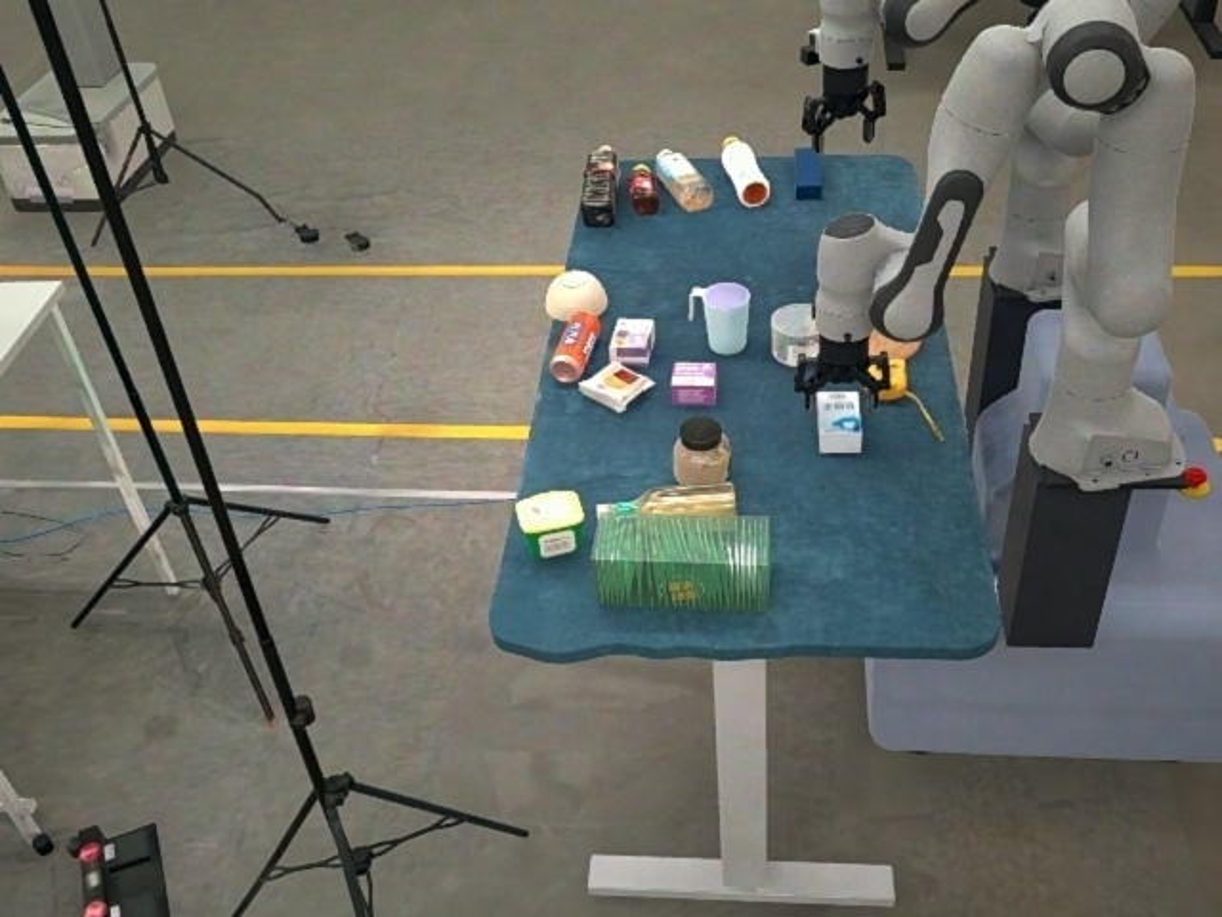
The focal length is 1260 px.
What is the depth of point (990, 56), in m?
1.547
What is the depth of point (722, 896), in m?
2.320
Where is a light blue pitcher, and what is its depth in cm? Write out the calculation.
Pixel: (734, 300)
Edge pixels: (719, 282), (719, 353)
Size in pixels = 353 - 282 = 71 px
True size ≈ 12.3 cm
Depth = focal length · true size / size in pixels = 1260 · 12.3 / 71 = 218.3 cm
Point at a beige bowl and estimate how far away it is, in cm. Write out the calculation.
Pixel: (573, 287)
Edge pixels: (546, 296), (605, 296)
Size in pixels = 605 - 546 = 59 px
True size ≈ 10.9 cm
Depth = focal length · true size / size in pixels = 1260 · 10.9 / 59 = 232.8 cm
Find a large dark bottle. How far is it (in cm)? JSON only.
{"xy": [596, 213], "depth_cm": 254.3}
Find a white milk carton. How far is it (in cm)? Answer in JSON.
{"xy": [831, 415], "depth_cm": 200.0}
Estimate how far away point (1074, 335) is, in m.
1.791
